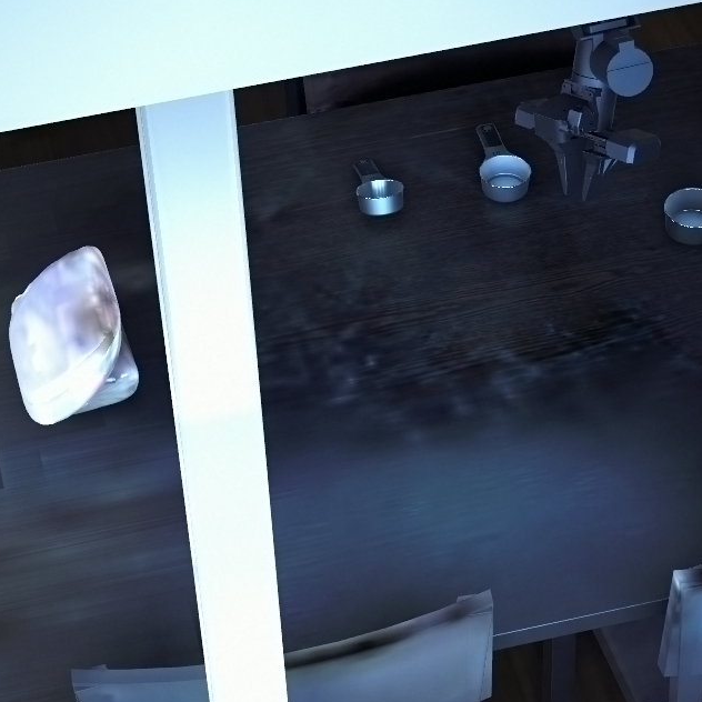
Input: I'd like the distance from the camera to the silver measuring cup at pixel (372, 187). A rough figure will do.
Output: approx. 3.1 metres
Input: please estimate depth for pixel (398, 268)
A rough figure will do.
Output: approx. 3.0 metres
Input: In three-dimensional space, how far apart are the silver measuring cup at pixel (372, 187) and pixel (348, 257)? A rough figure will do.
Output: approx. 0.1 metres
